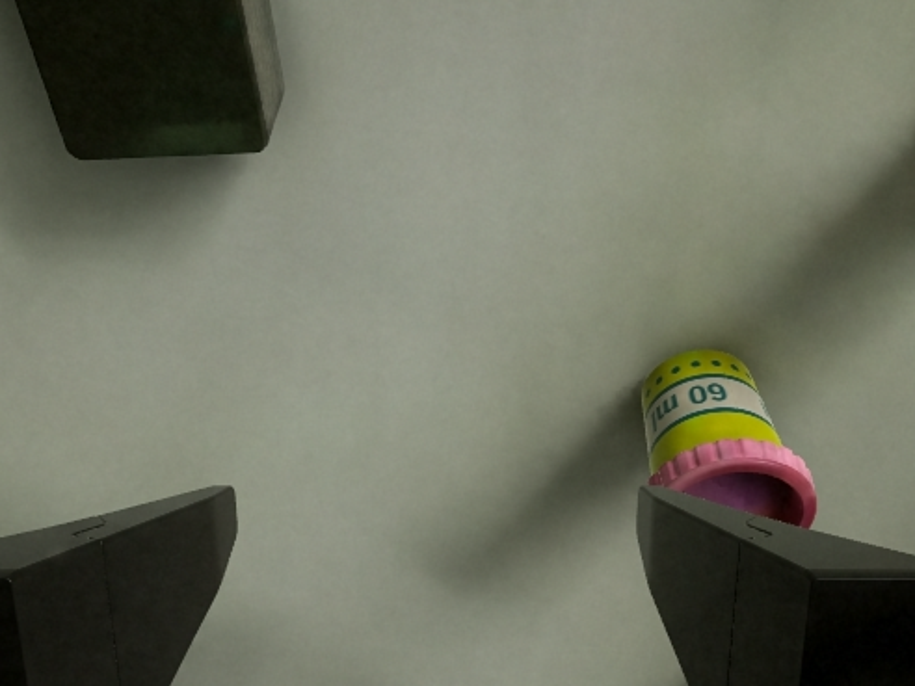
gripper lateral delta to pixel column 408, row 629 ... left: 2.1 cm
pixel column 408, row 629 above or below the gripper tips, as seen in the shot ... below
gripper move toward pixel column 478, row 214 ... right: 0.9 cm / up: 3.4 cm / forward: 11.1 cm
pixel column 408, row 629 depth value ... 41.1 cm
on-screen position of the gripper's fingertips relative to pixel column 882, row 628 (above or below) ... above
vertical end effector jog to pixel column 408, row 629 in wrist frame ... down: 16.4 cm
